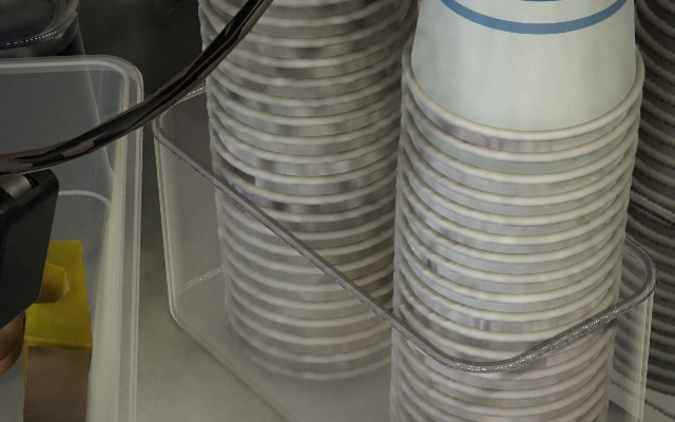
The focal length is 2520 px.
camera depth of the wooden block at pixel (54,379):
41.1in
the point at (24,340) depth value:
42.0in
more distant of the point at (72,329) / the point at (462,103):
the point at (72,329)
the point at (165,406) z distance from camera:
42.3in
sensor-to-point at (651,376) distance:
40.8in
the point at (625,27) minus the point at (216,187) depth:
-5.6in
